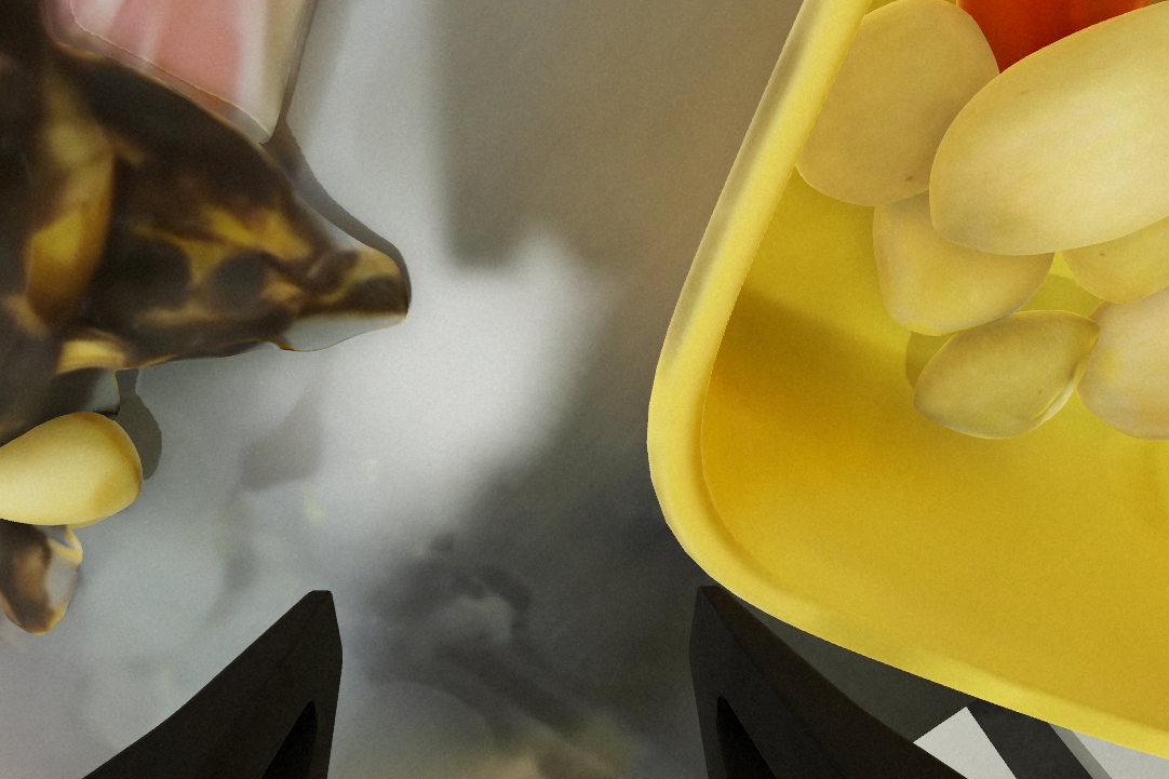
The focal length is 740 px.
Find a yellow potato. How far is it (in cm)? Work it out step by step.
Location: (1028, 183)
Edge pixels: (1044, 47), (1109, 240)
Apparent span = sqrt((1109 - 1044)^2 + (240 - 47)^2) = 204 px
Physical span: about 3.7 cm
Distance from the camera = focal length * physical span / apparent span = 740 * 3.7 / 204 = 13.4 cm
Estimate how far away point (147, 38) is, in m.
0.164
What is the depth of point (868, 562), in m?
0.150
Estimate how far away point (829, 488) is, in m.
0.170
